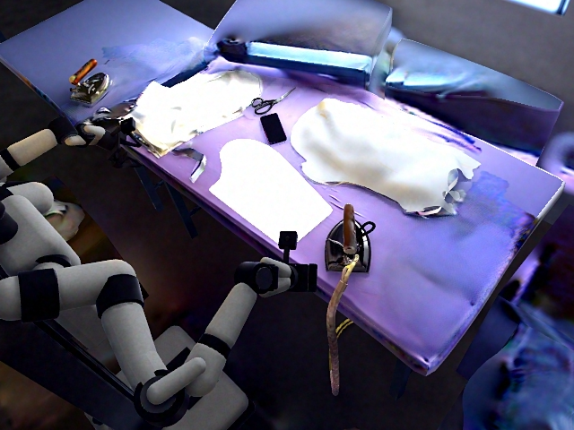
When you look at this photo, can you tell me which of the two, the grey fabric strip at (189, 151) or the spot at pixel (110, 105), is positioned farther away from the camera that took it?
spot at pixel (110, 105)

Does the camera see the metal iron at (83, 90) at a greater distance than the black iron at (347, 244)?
Yes

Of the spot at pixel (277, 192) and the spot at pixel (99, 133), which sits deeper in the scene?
spot at pixel (277, 192)

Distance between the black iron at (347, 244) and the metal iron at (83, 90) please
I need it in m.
1.43

